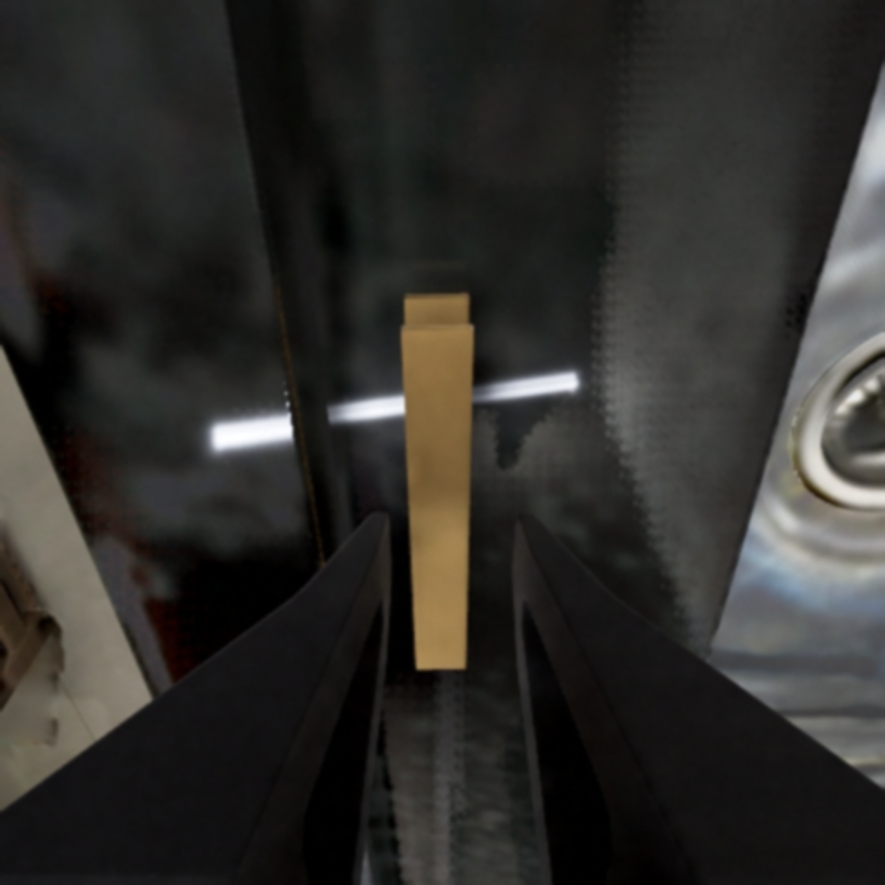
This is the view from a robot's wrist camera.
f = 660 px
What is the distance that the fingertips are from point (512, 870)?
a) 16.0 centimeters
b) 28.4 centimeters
a
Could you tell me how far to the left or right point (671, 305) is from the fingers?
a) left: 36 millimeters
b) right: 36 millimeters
b
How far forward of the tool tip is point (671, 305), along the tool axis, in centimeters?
1.5 centimeters
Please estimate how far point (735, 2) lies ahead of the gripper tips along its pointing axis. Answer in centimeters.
1.5 centimeters
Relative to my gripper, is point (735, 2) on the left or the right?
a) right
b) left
a
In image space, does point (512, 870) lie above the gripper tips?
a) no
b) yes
a
